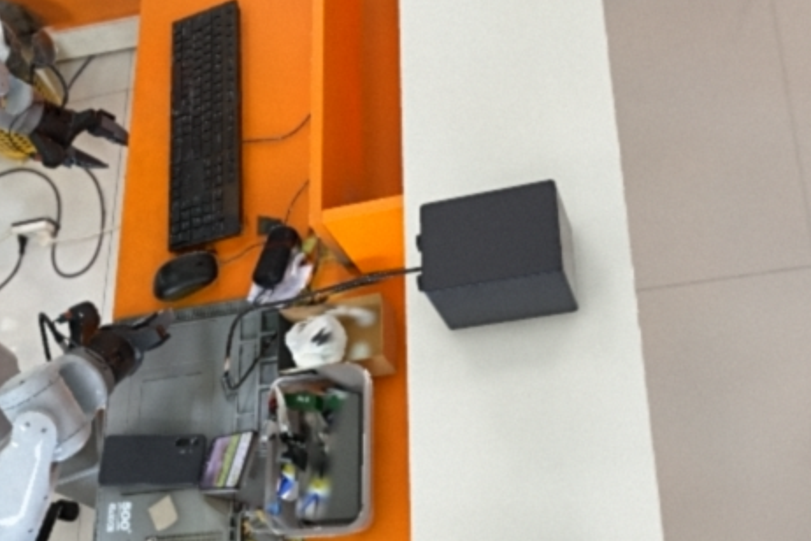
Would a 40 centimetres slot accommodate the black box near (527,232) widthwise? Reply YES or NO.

YES.

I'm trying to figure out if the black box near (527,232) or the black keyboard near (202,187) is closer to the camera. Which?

The black box.

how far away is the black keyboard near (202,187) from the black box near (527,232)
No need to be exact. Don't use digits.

Sixty-eight centimetres.

